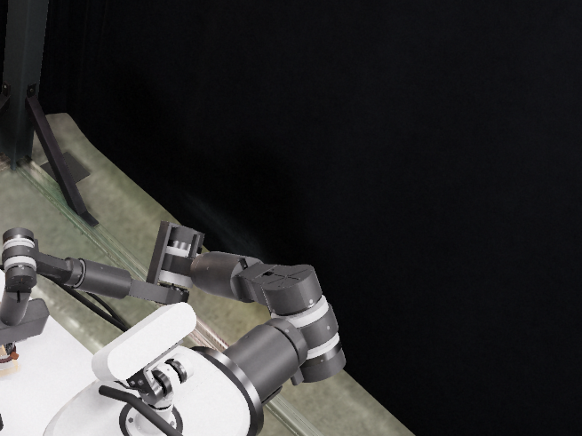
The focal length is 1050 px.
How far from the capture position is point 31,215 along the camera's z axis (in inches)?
128.64

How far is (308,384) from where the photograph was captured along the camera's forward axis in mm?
3115

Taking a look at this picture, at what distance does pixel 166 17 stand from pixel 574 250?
4.058 feet

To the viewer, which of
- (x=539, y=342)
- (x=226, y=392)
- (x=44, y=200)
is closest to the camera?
(x=226, y=392)

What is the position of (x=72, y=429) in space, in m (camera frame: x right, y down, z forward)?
(-0.300, 0.290, 1.411)

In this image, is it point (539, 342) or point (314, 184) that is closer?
point (539, 342)

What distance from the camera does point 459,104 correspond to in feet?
7.53

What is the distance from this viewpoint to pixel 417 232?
8.374ft

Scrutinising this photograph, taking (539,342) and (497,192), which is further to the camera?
(539,342)

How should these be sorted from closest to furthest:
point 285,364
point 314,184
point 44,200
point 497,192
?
point 285,364, point 497,192, point 314,184, point 44,200

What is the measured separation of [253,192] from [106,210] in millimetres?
679

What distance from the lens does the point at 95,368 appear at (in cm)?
132.2

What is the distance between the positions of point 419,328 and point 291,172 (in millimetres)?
519

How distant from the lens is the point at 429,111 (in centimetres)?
237.0

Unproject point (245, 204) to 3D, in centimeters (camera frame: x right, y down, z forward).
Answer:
(-12.8, -3.7, 295.5)

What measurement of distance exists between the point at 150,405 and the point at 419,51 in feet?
3.87

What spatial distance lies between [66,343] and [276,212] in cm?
81.3

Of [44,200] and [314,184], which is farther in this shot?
[44,200]

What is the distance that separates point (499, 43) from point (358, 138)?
475 mm

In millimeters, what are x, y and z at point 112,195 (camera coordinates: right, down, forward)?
(-583, -73, 3418)

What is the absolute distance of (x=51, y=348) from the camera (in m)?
2.24

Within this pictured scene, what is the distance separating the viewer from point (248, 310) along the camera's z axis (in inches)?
127.74

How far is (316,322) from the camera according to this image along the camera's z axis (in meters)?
1.74
